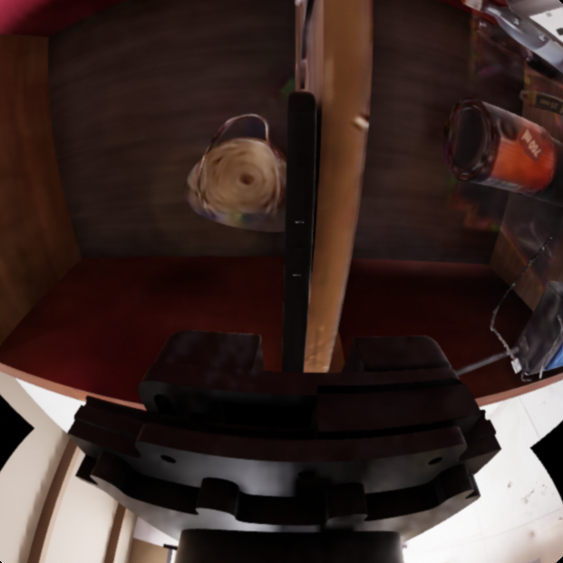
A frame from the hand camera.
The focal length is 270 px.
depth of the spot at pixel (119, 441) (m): 0.035
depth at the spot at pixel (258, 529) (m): 0.034
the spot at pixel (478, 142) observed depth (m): 0.208
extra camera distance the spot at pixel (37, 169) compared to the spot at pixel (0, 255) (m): 0.057
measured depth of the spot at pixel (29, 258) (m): 0.322
